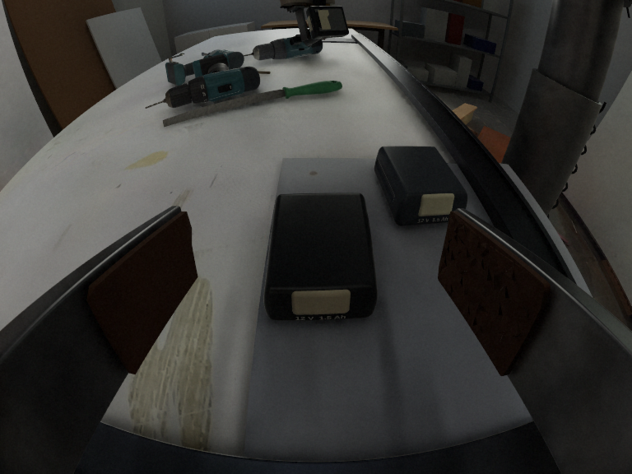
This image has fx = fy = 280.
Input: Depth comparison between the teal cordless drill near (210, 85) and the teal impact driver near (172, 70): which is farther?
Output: teal impact driver
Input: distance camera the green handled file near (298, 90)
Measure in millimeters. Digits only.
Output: 423
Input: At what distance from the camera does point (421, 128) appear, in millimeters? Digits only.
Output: 360
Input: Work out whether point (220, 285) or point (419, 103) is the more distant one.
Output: point (419, 103)
